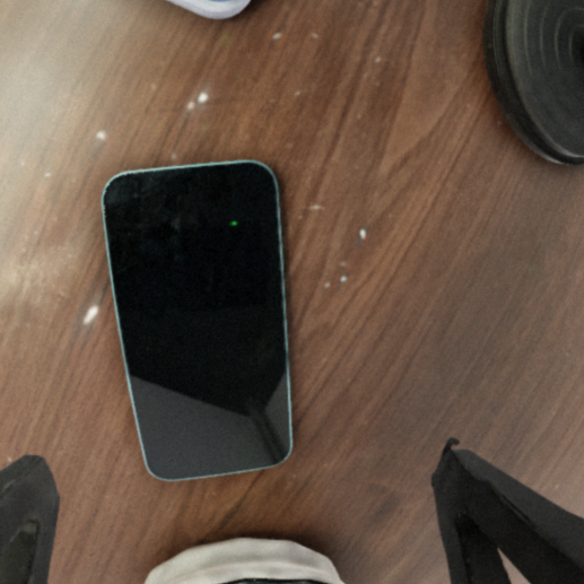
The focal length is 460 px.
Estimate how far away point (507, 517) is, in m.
0.061
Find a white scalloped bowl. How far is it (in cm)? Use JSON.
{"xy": [179, 581], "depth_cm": 18.1}
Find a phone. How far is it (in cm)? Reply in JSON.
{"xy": [215, 290], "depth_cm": 18.6}
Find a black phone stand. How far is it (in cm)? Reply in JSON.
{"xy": [561, 83], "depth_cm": 17.8}
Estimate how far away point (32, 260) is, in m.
0.185
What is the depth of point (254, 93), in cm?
18.4
